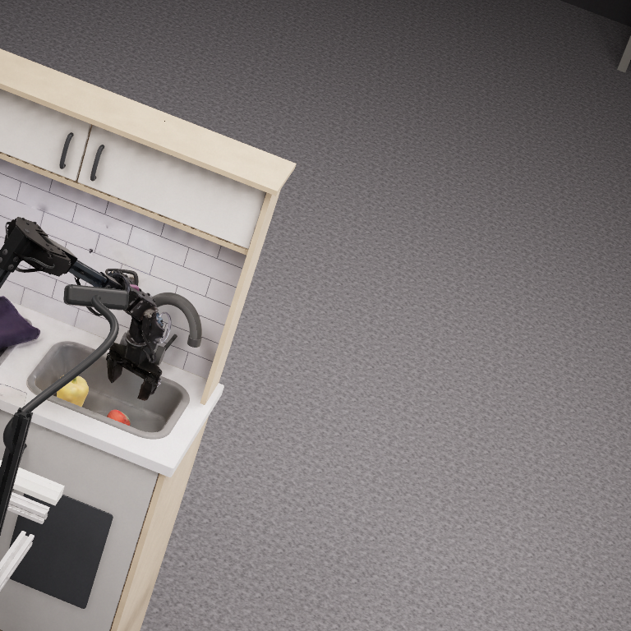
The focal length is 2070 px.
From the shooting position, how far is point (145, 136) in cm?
313.5

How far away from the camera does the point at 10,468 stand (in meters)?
2.765

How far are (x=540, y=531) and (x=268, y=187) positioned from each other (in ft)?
5.263

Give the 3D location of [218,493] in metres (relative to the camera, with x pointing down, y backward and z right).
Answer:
(0.364, -4.246, -0.199)

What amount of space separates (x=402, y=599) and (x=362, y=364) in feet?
2.774

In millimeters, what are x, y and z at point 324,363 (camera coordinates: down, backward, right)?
(111, -4792, 22)

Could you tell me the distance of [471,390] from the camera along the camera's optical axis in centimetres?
487.9

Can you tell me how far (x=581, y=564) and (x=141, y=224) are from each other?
153.3 cm

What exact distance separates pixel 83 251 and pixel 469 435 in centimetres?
157.3

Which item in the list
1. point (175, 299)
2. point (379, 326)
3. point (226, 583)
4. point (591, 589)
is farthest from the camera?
point (379, 326)

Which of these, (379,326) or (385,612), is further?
(379,326)

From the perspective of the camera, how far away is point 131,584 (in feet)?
10.839

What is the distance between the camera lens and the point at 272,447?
444.3 centimetres

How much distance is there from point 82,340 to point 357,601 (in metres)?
0.970

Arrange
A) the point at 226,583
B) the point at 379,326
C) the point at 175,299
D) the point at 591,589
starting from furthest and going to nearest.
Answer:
the point at 379,326, the point at 591,589, the point at 226,583, the point at 175,299

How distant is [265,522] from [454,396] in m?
0.793

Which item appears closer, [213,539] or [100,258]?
[100,258]

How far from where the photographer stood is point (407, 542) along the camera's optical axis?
4292mm

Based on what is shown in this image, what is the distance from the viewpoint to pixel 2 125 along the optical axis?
3229mm

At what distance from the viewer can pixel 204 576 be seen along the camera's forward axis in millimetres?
4005

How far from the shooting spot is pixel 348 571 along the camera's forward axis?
13.619ft

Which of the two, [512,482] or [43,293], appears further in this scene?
[512,482]

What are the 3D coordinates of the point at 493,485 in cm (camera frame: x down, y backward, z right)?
(37.3, -456.6, 39.1)
